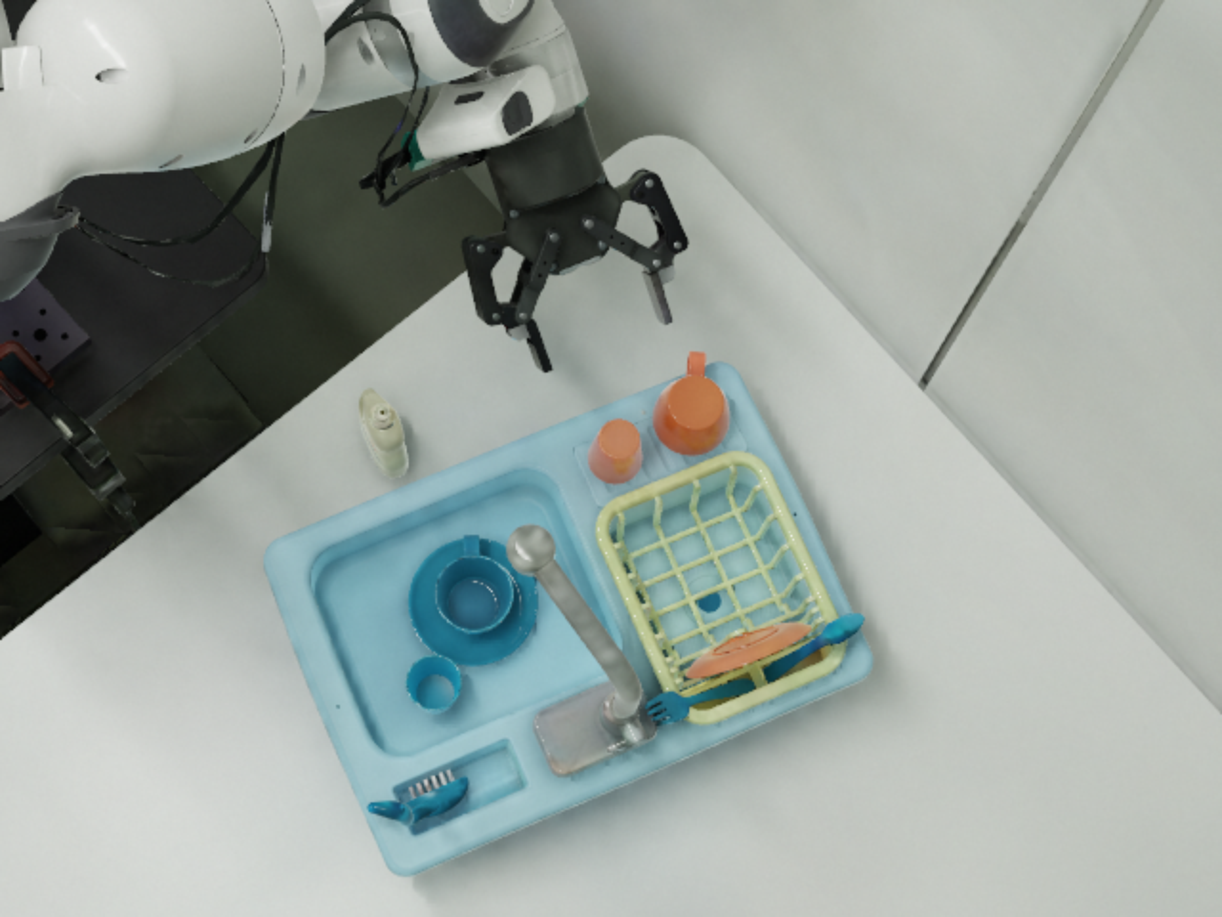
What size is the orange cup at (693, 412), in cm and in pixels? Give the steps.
Physical span ≈ 6.2 cm
Edges: (669, 448), (715, 382)
Span in pixels = sqrt((715 - 669)^2 + (448 - 382)^2) = 80 px
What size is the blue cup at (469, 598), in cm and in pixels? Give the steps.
Physical span ≈ 6.0 cm
Edges: (452, 626), (494, 561)
Span in pixels = sqrt((494 - 452)^2 + (626 - 561)^2) = 77 px
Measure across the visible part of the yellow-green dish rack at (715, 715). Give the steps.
Physical span ≈ 18.1 cm
Edges: (671, 476), (771, 699)
Span in pixels = sqrt((771 - 671)^2 + (699 - 476)^2) = 244 px
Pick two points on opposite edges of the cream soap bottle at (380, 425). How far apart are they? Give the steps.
Physical span ≈ 7.6 cm
Edges: (368, 388), (397, 477)
Span in pixels = sqrt((397 - 368)^2 + (477 - 388)^2) = 94 px
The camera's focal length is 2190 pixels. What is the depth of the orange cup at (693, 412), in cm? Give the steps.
Distance = focal length * physical span / span in pixels = 2190 * 6.2 / 80 = 169.7 cm
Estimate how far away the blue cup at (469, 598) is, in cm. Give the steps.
Distance = focal length * physical span / span in pixels = 2190 * 6.0 / 77 = 170.6 cm
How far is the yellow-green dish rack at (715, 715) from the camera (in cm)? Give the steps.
Distance = focal length * physical span / span in pixels = 2190 * 18.1 / 244 = 162.5 cm
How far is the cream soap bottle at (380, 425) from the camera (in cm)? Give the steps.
Distance = focal length * physical span / span in pixels = 2190 * 7.6 / 94 = 177.1 cm
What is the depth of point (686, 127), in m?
1.822
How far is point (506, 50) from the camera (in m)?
1.403
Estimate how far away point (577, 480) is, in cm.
164.0
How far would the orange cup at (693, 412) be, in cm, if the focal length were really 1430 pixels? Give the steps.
Distance = focal length * physical span / span in pixels = 1430 * 6.2 / 80 = 110.8 cm
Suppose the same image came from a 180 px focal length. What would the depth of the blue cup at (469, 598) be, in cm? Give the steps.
Distance = focal length * physical span / span in pixels = 180 * 6.0 / 77 = 14.0 cm
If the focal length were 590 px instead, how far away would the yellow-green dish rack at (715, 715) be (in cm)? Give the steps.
Distance = focal length * physical span / span in pixels = 590 * 18.1 / 244 = 43.8 cm
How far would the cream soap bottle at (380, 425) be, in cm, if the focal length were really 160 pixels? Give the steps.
Distance = focal length * physical span / span in pixels = 160 * 7.6 / 94 = 12.9 cm
